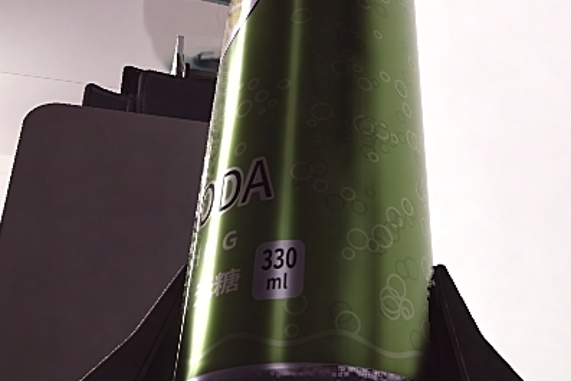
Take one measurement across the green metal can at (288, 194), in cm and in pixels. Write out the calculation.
Actual size: about 5.3 cm
Opposite edges: (198, 194), (428, 194)
Size in pixels = 428 - 198 = 230 px
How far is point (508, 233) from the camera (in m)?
0.45
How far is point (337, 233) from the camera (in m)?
0.14
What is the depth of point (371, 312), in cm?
13.4
